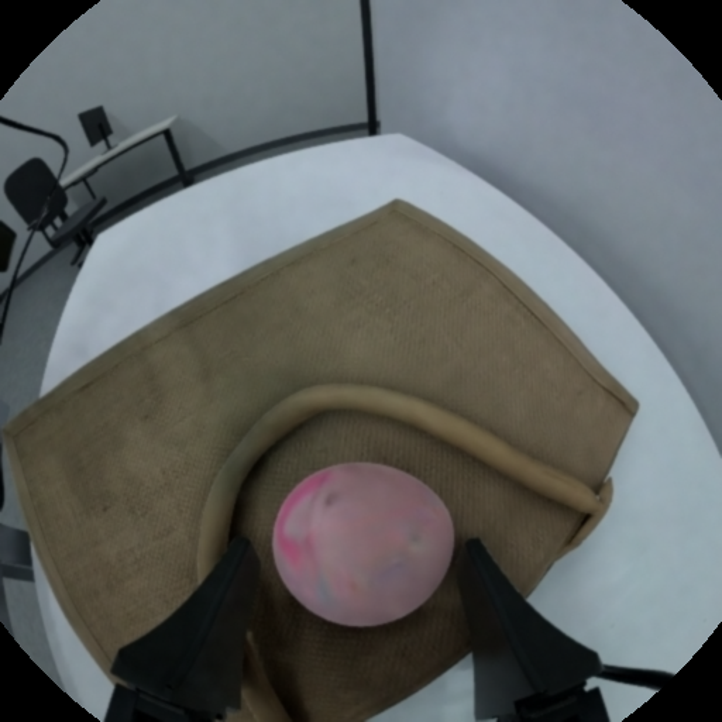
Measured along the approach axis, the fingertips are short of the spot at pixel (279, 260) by 15.1 cm.
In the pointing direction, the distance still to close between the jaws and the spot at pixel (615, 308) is 17.2 cm.
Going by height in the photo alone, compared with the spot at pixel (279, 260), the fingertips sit lower.
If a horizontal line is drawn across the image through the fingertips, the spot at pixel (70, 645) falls below it.
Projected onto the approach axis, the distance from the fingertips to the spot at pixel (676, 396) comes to 8.5 cm.
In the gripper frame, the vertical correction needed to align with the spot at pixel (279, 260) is 9.9 cm up.
